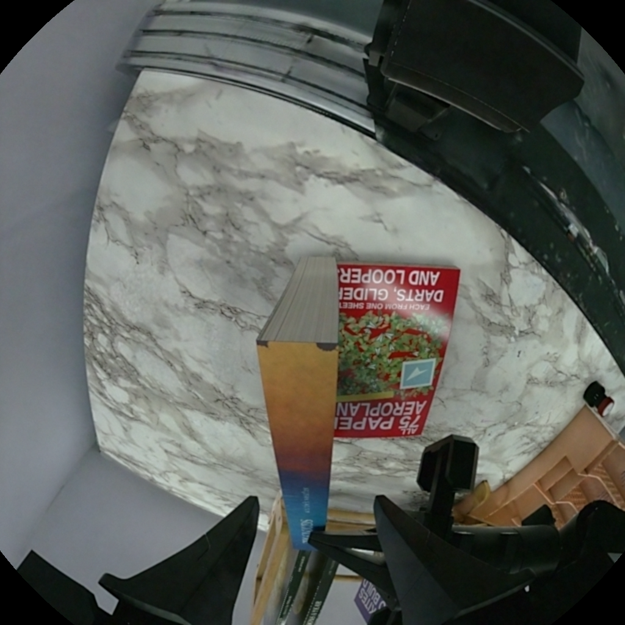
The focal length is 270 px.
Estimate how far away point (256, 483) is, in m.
0.38
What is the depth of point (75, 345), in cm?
33.6
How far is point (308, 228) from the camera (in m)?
0.22
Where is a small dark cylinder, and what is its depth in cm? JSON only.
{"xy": [596, 396], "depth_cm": 23.7}
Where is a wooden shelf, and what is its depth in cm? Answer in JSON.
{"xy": [280, 514], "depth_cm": 27.9}
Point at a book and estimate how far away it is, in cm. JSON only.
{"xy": [306, 343], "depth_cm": 8.6}
